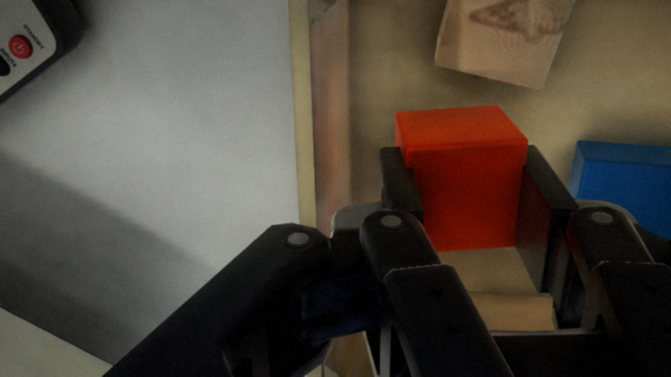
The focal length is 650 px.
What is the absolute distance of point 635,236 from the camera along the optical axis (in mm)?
120

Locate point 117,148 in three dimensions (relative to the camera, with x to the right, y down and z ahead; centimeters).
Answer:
(-8.0, -1.5, 23.8)

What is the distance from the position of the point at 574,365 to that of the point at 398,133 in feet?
0.279

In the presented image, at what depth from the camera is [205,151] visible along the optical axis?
0.232 meters

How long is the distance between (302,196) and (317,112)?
0.021 metres

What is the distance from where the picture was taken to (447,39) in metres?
0.167

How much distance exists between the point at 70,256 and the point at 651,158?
0.711 feet

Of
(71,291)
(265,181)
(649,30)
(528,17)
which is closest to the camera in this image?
(528,17)

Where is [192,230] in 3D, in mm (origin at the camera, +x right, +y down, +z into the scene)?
(-55, 16, 249)

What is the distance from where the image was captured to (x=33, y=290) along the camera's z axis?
0.277 metres

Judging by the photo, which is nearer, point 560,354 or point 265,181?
point 560,354

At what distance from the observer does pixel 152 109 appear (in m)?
0.228

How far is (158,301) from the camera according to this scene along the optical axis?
268 millimetres

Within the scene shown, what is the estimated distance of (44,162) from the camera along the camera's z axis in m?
0.246

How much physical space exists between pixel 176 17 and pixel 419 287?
0.147 meters

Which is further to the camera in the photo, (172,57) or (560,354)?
(172,57)

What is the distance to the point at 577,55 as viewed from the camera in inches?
7.53
